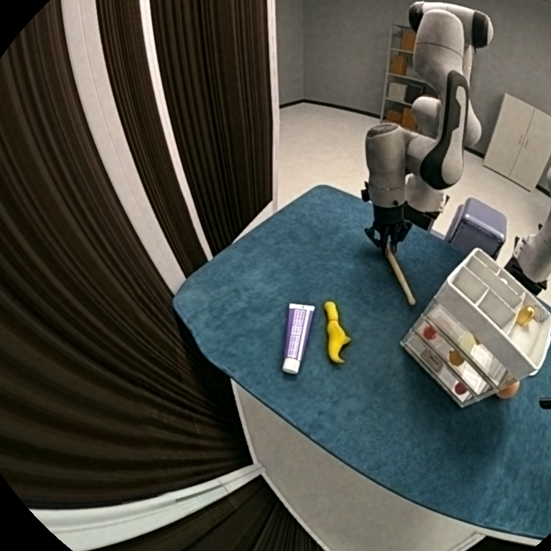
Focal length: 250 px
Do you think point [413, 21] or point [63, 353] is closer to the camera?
point [63, 353]
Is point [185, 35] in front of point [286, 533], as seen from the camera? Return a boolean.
false
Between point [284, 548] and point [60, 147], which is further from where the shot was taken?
point [284, 548]
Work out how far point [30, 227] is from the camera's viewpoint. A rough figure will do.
17 cm
